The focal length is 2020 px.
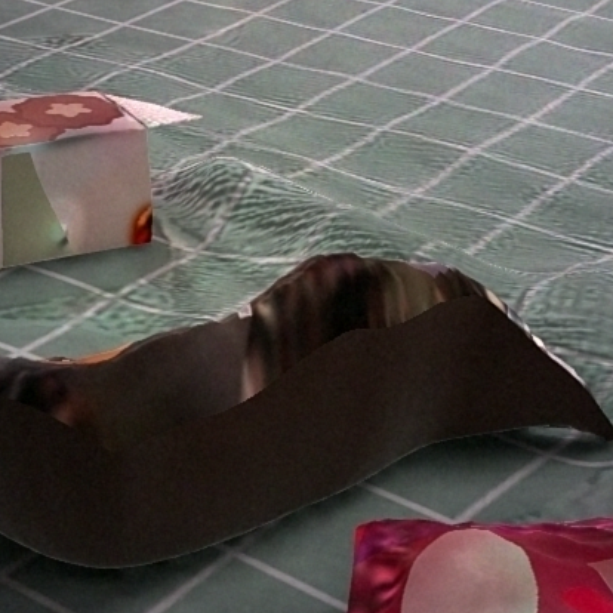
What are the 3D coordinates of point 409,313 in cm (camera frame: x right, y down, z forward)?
(2.6, 0.2, 51.2)

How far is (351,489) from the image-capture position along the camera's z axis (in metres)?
0.532

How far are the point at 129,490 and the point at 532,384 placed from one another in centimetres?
13.3

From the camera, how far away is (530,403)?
55.2 cm

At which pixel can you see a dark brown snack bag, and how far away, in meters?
(37, 439), 0.464 meters

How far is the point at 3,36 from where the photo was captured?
0.853 m

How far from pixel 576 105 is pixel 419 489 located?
12.34 inches

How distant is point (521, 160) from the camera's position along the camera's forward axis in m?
0.747

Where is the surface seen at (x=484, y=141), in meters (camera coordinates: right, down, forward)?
(0.067, -0.062, 0.763)

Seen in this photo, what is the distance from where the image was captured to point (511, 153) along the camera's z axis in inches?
29.66

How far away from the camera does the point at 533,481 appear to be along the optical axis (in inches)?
21.27

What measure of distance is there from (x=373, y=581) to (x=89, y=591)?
73 mm

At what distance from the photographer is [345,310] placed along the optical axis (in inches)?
19.59

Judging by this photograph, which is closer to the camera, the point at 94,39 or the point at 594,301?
the point at 594,301

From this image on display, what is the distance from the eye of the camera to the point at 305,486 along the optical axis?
514 mm

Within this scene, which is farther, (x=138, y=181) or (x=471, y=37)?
(x=471, y=37)

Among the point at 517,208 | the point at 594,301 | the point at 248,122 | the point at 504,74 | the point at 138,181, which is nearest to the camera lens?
the point at 594,301
